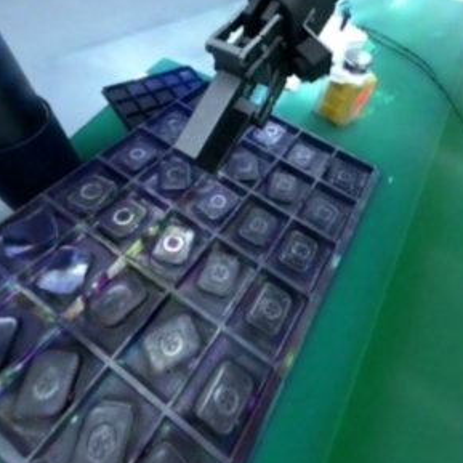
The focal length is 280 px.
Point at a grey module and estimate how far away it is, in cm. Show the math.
Pixel: (63, 279)
Edge pixels: (49, 262), (84, 279)
Apparent size = sqrt((84 - 49)^2 + (279 - 262)^2) = 39 px
Real size ≈ 4.1 cm
Distance from the camera = focal length * real size / apparent size = 280 * 4.1 / 39 = 29.4 cm
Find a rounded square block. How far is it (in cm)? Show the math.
Pixel: (223, 394)
Edge pixels: (203, 384), (243, 410)
Apparent size = sqrt((243 - 203)^2 + (410 - 384)^2) = 48 px
Real size ≈ 4.0 cm
Distance from the camera = focal length * real size / apparent size = 280 * 4.0 / 48 = 23.3 cm
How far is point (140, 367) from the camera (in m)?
0.253
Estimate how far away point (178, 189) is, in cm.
35.6
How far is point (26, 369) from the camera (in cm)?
24.2
